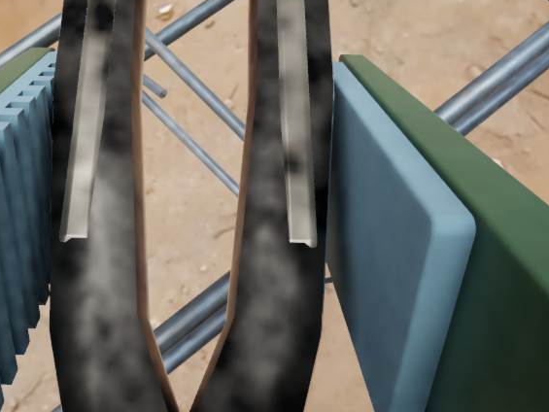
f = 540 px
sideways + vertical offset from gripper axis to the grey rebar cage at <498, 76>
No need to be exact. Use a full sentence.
The alignment correction needed for the grey rebar cage at <498, 76> in gripper coordinates is 4 inches right and 1 inch down.
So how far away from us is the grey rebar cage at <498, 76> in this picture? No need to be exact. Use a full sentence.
Relative to the camera, the grey rebar cage at <498, 76> sits at a depth of 8 inches.
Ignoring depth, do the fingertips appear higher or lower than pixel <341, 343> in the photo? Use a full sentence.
In the photo, the fingertips appear higher than pixel <341, 343>.
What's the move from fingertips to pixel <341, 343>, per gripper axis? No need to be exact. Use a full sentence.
The gripper-frame move from the fingertips to pixel <341, 343> is 4 inches right, 11 inches down and 9 inches forward.
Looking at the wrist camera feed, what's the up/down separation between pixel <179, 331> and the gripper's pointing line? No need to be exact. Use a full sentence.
In the wrist view, the vertical jog that puts the tool tip in line with pixel <179, 331> is 4 inches down.
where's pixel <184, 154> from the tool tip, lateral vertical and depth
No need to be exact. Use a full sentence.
For the jaws to reach pixel <184, 154>, they need to travel 1 inch left, 6 inches down and 14 inches forward.
